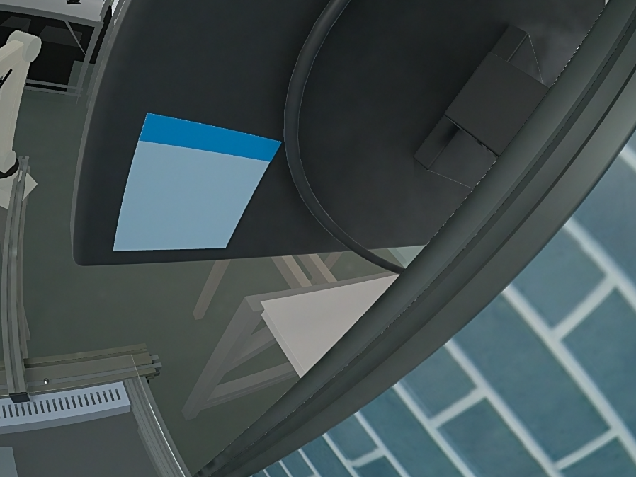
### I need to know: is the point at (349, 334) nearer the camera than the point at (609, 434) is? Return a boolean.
False

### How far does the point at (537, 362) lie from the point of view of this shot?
The point at (537, 362) sits about 117 mm away.

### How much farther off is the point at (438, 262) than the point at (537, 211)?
By about 31 mm.

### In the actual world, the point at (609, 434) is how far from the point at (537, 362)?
Approximately 56 mm.

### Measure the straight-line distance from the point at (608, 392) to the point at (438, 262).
103 mm or so.

